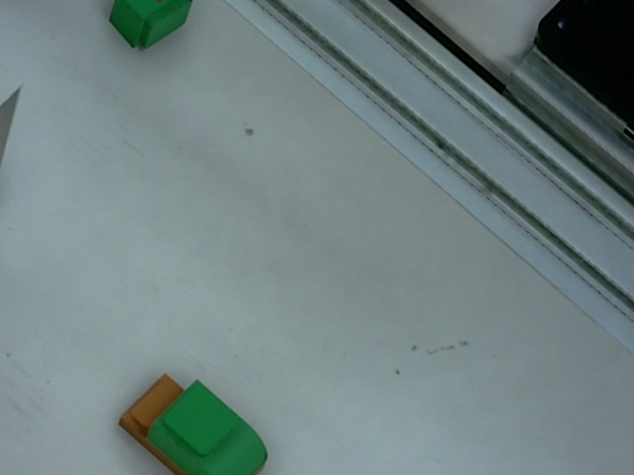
Tell me the distance between the camera and the orange toy brick at (x=135, y=424). In meters, please. Answer in a sentence. -> The photo places the orange toy brick at (x=135, y=424) at a depth of 2.2 m.
More than 0.94 m between the camera and point (x=139, y=280)? Return a boolean. -> true
Checking: how far is point (x=198, y=470) from my camera right now in meters? Answer in a sentence. -> In this image, the depth of point (x=198, y=470) is roughly 2.2 m.
Estimate the camera's range to point (x=533, y=329). In meters, please. Answer in a sentence. -> Point (x=533, y=329) is at a depth of 2.3 m.
What's the distance to point (x=382, y=190) from the camera position in meters? Answer in a sentence. -> The estimated depth of point (x=382, y=190) from the camera is 2.3 m.
